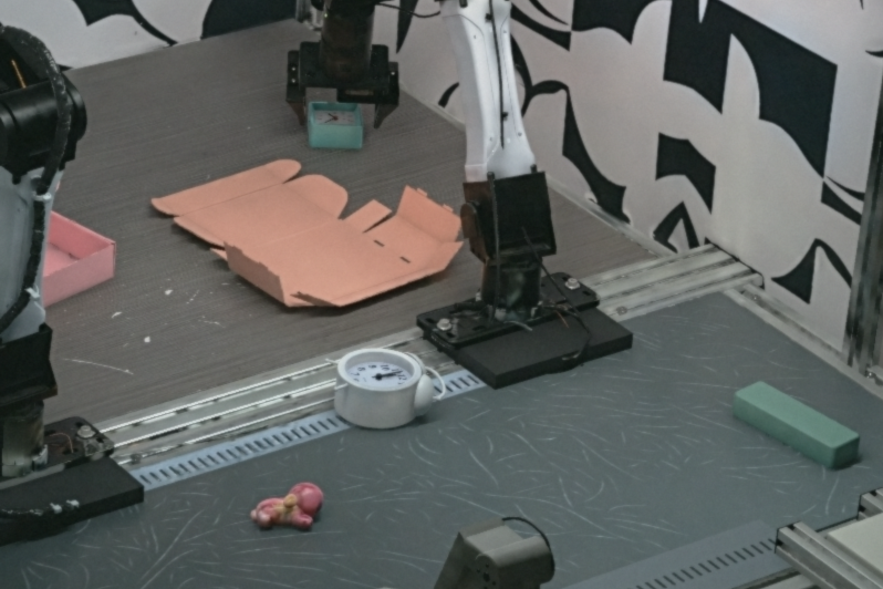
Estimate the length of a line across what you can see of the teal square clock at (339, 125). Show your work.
Physical size ≈ 6.3 cm
Opposite edges: (307, 125), (362, 125)
Size in the image = 362 - 307 = 55 px
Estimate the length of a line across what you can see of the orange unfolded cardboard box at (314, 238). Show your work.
Physical size ≈ 34.3 cm
Opposite edges: (150, 202), (445, 267)
Size in the image = √((445 - 150)² + (267 - 202)²) = 302 px
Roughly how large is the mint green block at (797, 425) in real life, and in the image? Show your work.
Physical size ≈ 14.5 cm
Opposite edges: (735, 391), (855, 457)
Size in the image = √((855 - 735)² + (457 - 391)²) = 137 px
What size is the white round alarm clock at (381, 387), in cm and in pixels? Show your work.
Physical size ≈ 11.4 cm
Opposite edges: (335, 397), (439, 375)
Size in the image = √((439 - 335)² + (397 - 375)²) = 106 px
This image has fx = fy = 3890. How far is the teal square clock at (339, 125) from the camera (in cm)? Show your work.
Distance = focal length × physical size / size in the image = 3890 × 6.3 / 55 = 445.6 cm
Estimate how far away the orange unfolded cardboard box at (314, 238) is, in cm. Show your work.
Distance = focal length × physical size / size in the image = 3890 × 34.3 / 302 = 441.8 cm
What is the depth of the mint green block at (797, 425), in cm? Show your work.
Distance = focal length × physical size / size in the image = 3890 × 14.5 / 137 = 411.7 cm
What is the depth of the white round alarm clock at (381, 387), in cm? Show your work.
Distance = focal length × physical size / size in the image = 3890 × 11.4 / 106 = 418.4 cm
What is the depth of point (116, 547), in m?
3.682
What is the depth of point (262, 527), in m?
3.737
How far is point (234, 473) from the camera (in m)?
3.821
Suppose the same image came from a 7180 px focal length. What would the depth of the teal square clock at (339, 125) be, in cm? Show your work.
Distance = focal length × physical size / size in the image = 7180 × 6.3 / 55 = 822.4 cm
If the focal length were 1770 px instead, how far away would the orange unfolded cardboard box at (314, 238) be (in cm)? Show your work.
Distance = focal length × physical size / size in the image = 1770 × 34.3 / 302 = 201.0 cm
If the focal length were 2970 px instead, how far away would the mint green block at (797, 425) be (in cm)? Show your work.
Distance = focal length × physical size / size in the image = 2970 × 14.5 / 137 = 314.3 cm
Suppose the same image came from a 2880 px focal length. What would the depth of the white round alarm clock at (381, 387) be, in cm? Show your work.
Distance = focal length × physical size / size in the image = 2880 × 11.4 / 106 = 309.7 cm
